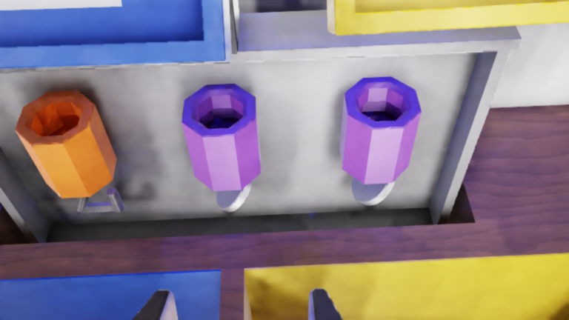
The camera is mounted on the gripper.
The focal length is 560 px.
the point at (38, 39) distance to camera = 2.9 in
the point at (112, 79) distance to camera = 5.3 in
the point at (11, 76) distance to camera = 5.2 in
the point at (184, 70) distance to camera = 5.2 in
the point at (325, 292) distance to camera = 4.0 in
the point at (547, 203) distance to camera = 6.2 in
